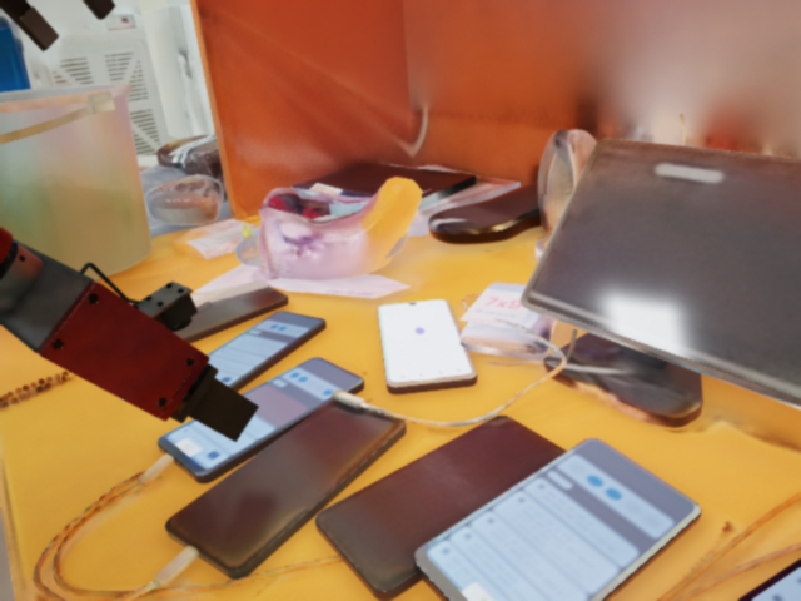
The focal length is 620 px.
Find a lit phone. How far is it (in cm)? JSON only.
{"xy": [541, 541], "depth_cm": 35.2}
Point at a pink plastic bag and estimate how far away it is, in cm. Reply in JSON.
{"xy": [334, 252], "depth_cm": 72.5}
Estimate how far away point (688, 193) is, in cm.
48.4
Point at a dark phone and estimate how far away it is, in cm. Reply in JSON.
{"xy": [288, 502], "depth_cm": 40.4}
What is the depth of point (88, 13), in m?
1.35
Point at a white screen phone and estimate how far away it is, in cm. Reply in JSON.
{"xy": [422, 327], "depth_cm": 61.7}
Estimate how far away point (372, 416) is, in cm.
48.5
